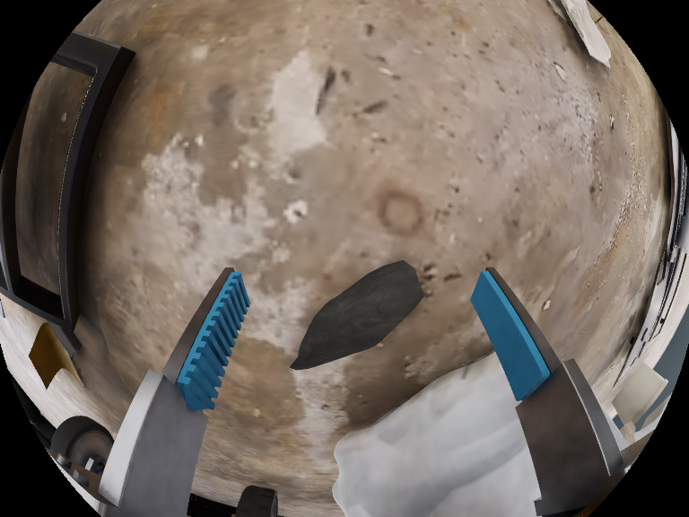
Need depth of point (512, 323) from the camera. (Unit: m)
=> 0.063 m.
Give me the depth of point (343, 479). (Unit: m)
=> 0.157 m.
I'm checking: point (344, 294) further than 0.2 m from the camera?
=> No.
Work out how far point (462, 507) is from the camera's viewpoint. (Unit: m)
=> 0.066 m.
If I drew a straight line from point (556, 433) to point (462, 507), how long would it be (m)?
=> 0.085 m.
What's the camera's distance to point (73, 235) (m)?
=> 0.094 m.
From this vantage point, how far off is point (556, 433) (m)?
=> 0.035 m.
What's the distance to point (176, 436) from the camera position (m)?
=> 0.039 m.
